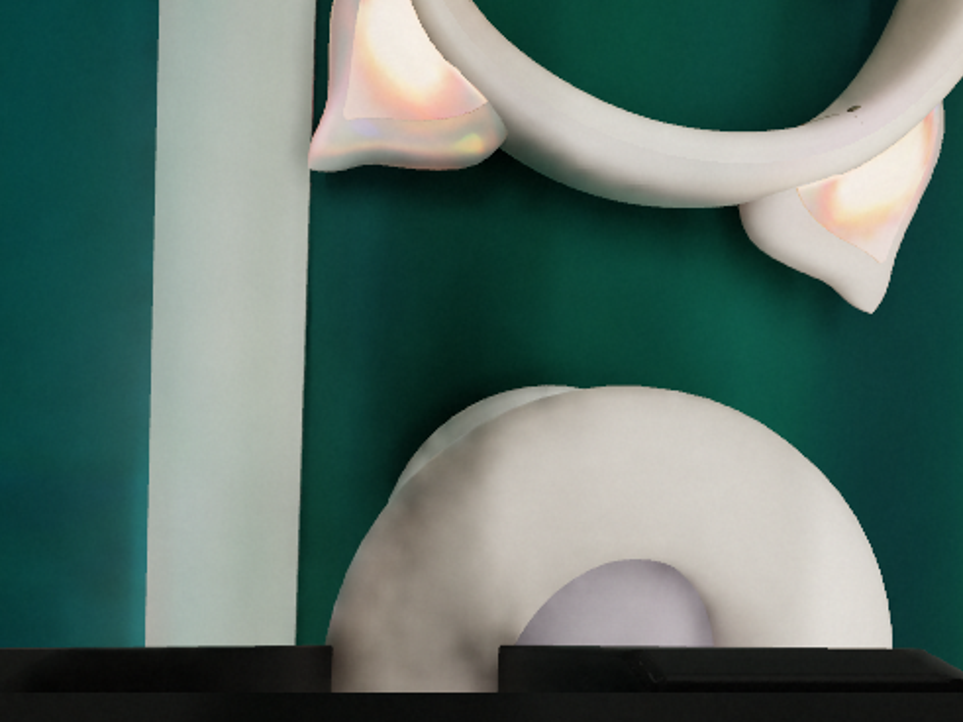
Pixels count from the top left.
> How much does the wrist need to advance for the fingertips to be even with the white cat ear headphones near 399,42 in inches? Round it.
2
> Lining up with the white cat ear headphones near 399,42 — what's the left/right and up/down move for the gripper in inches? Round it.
left by 0, up by 5
